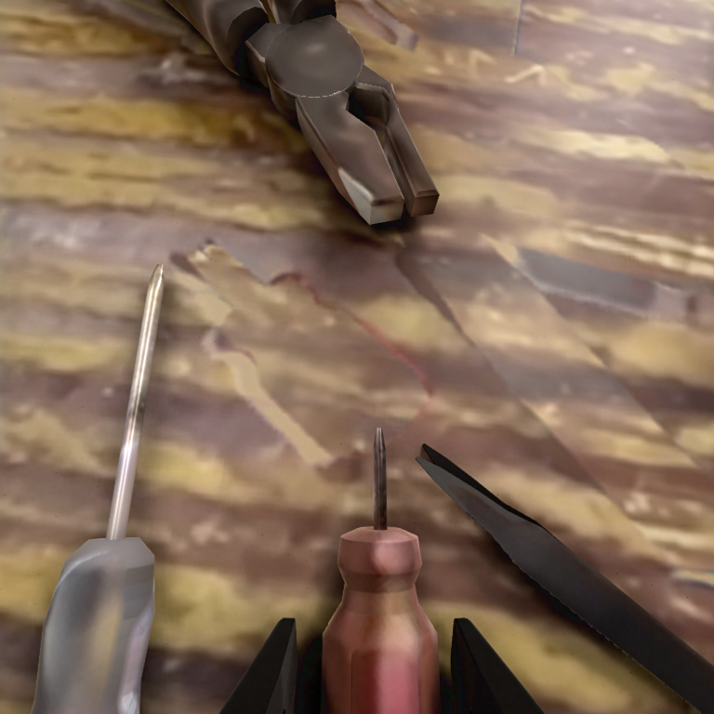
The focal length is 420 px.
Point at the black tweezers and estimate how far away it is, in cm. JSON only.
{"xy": [693, 680], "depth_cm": 9.2}
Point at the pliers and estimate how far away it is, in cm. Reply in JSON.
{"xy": [294, 59], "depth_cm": 12.2}
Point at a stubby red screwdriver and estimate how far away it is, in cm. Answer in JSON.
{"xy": [373, 677], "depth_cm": 7.6}
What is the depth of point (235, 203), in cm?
12.4
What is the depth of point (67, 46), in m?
0.14
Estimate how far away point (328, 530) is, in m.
0.10
